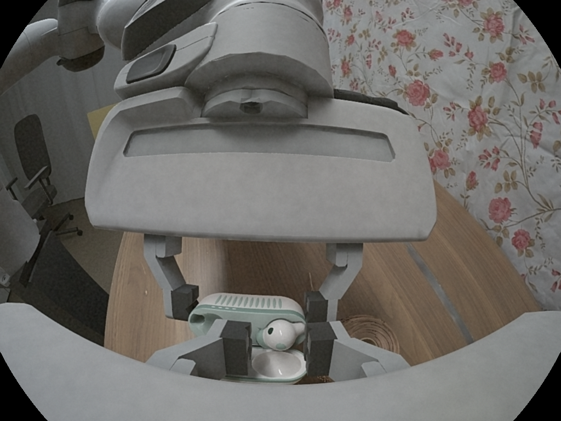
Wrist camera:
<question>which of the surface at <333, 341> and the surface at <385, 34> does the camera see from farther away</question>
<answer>The surface at <385, 34></answer>
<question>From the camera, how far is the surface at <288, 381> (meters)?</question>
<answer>0.073 m</answer>
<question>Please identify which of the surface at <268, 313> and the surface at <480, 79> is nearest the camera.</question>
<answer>The surface at <268, 313></answer>
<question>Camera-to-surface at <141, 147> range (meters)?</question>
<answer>0.096 m</answer>
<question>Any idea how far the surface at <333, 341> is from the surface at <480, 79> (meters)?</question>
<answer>0.592 m</answer>
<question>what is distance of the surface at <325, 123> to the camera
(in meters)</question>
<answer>0.097 m</answer>
